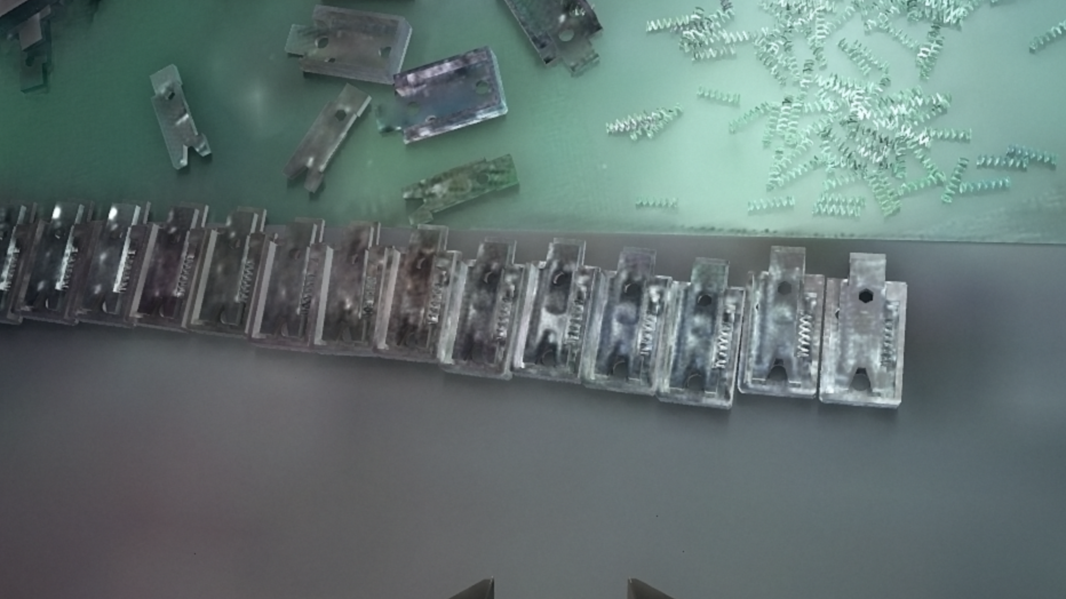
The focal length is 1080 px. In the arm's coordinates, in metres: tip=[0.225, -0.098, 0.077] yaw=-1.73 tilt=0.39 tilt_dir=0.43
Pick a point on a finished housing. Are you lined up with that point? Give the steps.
Finished housing: pixel (494, 304)
Spot straight below the gripper: (616, 587)
Error right in the picture ~ -0.030 m
Error up in the picture ~ 0.071 m
Picture right, in the arm's axes = (cos(yaw), sin(yaw)) = (cos(-1.73), sin(-1.73)) = (-0.159, -0.987)
Picture up, in the arm's axes = (-sin(yaw), cos(yaw)) = (0.987, -0.159)
Move = error right * picture right + error up * picture up = -0.030 * (-0.159, -0.987) + 0.071 * (0.987, -0.159) = (0.075, 0.018) m
Target = tip + move = (0.225, -0.098) + (0.075, 0.018) = (0.300, -0.080) m
Distance to move = sqrt(0.075**2 + 0.018**2) = 0.077 m
Lined up (within 0.02 m)? 0.077 >= 0.02, so no
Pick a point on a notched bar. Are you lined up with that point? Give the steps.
Notched bar: pixel (321, 141)
Spot straight below the gripper: (616, 587)
Error right in the picture ~ -0.083 m
Error up in the picture ~ 0.123 m
Picture right, in the arm's axes = (cos(yaw), sin(yaw)) = (cos(-1.73), sin(-1.73)) = (-0.159, -0.987)
Picture up, in the arm's axes = (-sin(yaw), cos(yaw)) = (0.987, -0.159)
Move = error right * picture right + error up * picture up = -0.083 * (-0.159, -0.987) + 0.123 * (0.987, -0.159) = (0.135, 0.062) m
Target = tip + move = (0.225, -0.098) + (0.135, 0.062) = (0.360, -0.036) m
Distance to move = sqrt(0.135**2 + 0.062**2) = 0.149 m
Lined up (within 0.02 m)? 0.149 >= 0.02, so no
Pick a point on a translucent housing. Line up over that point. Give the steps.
Translucent housing: pixel (539, 7)
Spot straight below the gripper: (616, 587)
Error right in the picture ~ -0.019 m
Error up in the picture ~ 0.159 m
Picture right, in the arm's axes = (cos(yaw), sin(yaw)) = (cos(-1.73), sin(-1.73)) = (-0.159, -0.987)
Picture up, in the arm's axes = (-sin(yaw), cos(yaw)) = (0.987, -0.159)
Move = error right * picture right + error up * picture up = -0.019 * (-0.159, -0.987) + 0.159 * (0.987, -0.159) = (0.160, -0.007) m
Target = tip + move = (0.225, -0.098) + (0.160, -0.007) = (0.385, -0.105) m
Distance to move = sqrt(0.160**2 + (-0.007)**2) = 0.160 m
Lined up to begin with (within 0.02 m)? 0.160 >= 0.02, so no
